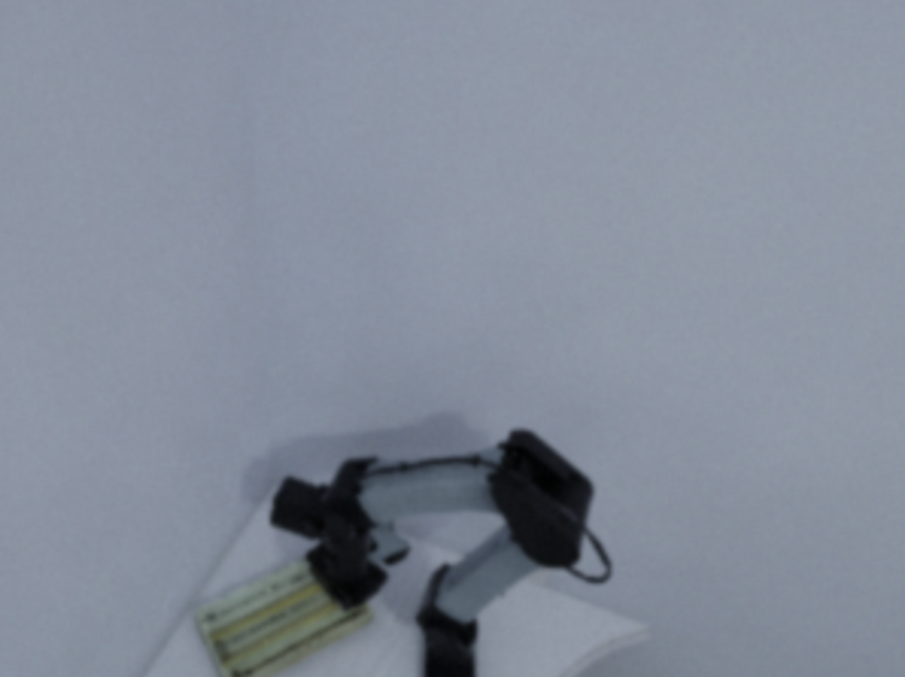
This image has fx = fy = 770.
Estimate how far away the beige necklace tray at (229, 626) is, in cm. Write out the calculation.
True span ≈ 14.0 cm
Edge pixels: (262, 576), (303, 658)
Span in pixels = sqrt((303 - 262)^2 + (658 - 576)^2) = 92 px
Depth = focal length * true span / span in pixels = 770 * 14.0 / 92 = 117.2 cm
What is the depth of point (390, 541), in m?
1.077
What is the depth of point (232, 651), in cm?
108.9
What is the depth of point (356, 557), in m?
0.990
